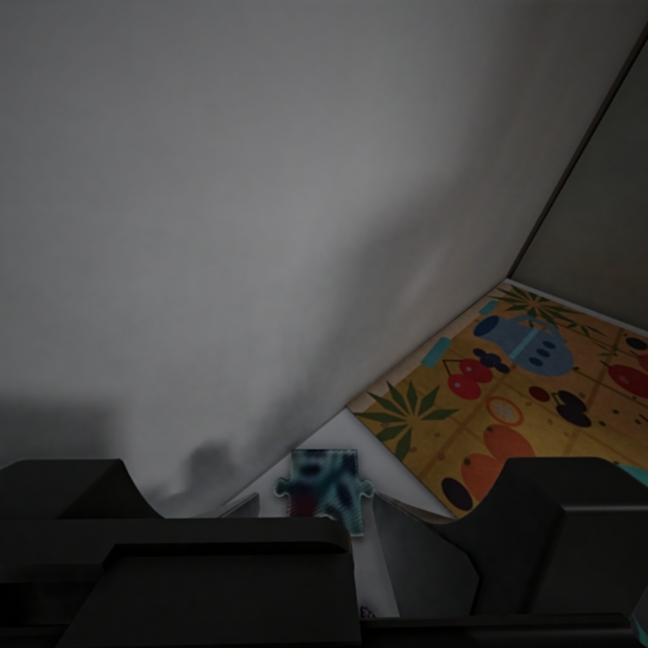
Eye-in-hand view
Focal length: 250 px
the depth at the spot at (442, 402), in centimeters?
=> Around 20.9 centimeters
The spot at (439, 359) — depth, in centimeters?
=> Around 24.5 centimeters
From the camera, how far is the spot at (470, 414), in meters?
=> Around 0.202 meters
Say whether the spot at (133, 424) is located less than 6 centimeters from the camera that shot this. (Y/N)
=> N
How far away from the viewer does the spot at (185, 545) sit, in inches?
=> Around 1.2 inches
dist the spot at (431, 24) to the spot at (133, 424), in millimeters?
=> Around 167 millimeters
